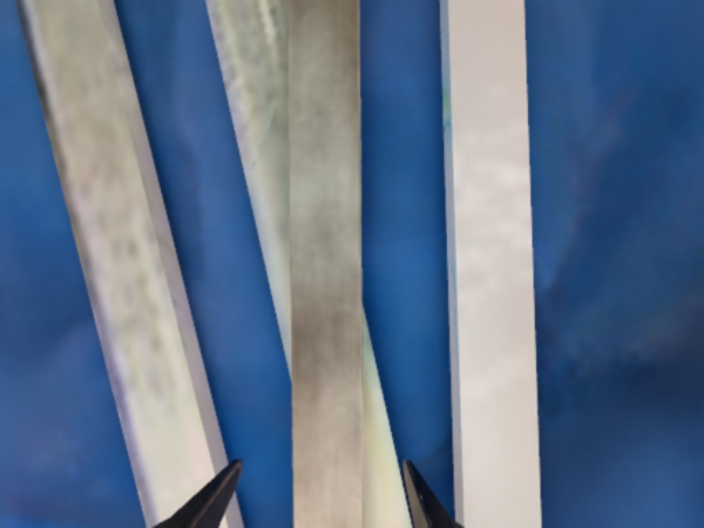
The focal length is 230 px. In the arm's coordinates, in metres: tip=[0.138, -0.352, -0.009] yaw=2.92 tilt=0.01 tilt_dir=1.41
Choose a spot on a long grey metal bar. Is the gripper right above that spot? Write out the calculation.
Long grey metal bar: pixel (316, 454)
Going straight down, the gripper lands at: (328, 425)
Gap right in the picture: about -0.007 m
Gap up in the picture: about -0.016 m
Picture right, in the arm's axes = (cos(yaw), sin(yaw)) = (cos(2.92), sin(2.92)) = (-0.976, 0.220)
Picture up, in the arm's axes = (-sin(yaw), cos(yaw)) = (-0.220, -0.976)
Move = gap right * picture right + gap up * picture up = -0.007 * (-0.976, 0.220) + (-0.016) * (-0.220, -0.976) = (0.010, 0.014) m
Goal = tip + move = (0.138, -0.352) + (0.010, 0.014) = (0.148, -0.338) m
Length of the move = sqrt(0.010^2 + 0.014^2) = 0.017 m
Lined up (within 0.02 m)? 0.017 < 0.02, so yes
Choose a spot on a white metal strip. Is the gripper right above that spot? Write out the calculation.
White metal strip: pixel (509, 439)
Going straight down, the gripper lands at: (328, 425)
Gap right in the picture: about 0.102 m
Gap up in the picture: about -0.015 m
Picture right, in the arm's axes = (cos(yaw), sin(yaw)) = (cos(2.92), sin(2.92)) = (-0.976, 0.220)
Picture up, in the arm's axes = (-sin(yaw), cos(yaw)) = (-0.220, -0.976)
Move = gap right * picture right + gap up * picture up = 0.102 * (-0.976, 0.220) + (-0.015) * (-0.220, -0.976) = (-0.096, 0.037) m
Goal = tip + move = (0.138, -0.352) + (-0.096, 0.037) = (0.042, -0.315) m
Length of the move = sqrt((-0.096)^2 + 0.037^2) = 0.103 m
Lined up (within 0.02 m)? 0.103 >= 0.02, so no
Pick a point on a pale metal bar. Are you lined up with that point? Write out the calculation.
Pale metal bar: pixel (98, 193)
Going straight down, the gripper lands at: (328, 425)
Gap right in the picture: about -0.136 m
Gap up in the picture: about 0.127 m
Picture right, in the arm's axes = (cos(yaw), sin(yaw)) = (cos(2.92), sin(2.92)) = (-0.976, 0.220)
Picture up, in the arm's axes = (-sin(yaw), cos(yaw)) = (-0.220, -0.976)
Move = gap right * picture right + gap up * picture up = -0.136 * (-0.976, 0.220) + 0.127 * (-0.220, -0.976) = (0.105, -0.154) m
Goal = tip + move = (0.138, -0.352) + (0.105, -0.154) = (0.243, -0.506) m
Length of the move = sqrt(0.105^2 + (-0.154)^2) = 0.186 m
Lined up (within 0.02 m)? 0.186 >= 0.02, so no
